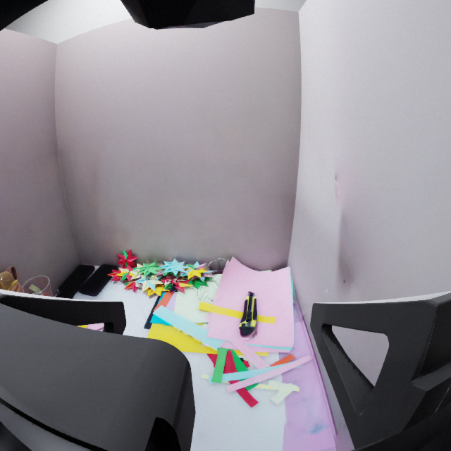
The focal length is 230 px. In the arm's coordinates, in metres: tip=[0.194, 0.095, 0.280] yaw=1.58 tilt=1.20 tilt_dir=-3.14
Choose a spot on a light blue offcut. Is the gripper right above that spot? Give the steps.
Light blue offcut: pixel (238, 375)
Where the gripper would land: (223, 446)
Offset right in the picture ≈ 0.031 m
Offset up in the picture ≈ 0.161 m
Picture right, in the arm's axes = (cos(yaw), sin(yaw)) = (cos(1.58), sin(1.58)) = (-0.009, 1.000)
Picture up, in the arm's axes = (-sin(yaw), cos(yaw)) = (-1.000, -0.009)
Move = offset right × picture right + offset up × picture up = 0.031 × (-0.009, 1.000) + 0.161 × (-1.000, -0.009) = (-0.161, 0.030) m
New position = tip + move = (0.194, 0.095) + (-0.161, 0.030) = (0.033, 0.125) m
Length of the move = √((-0.161)² + 0.030²) = 0.164 m
Lined up (within 0.02 m)? 0.164 ≥ 0.02, so no
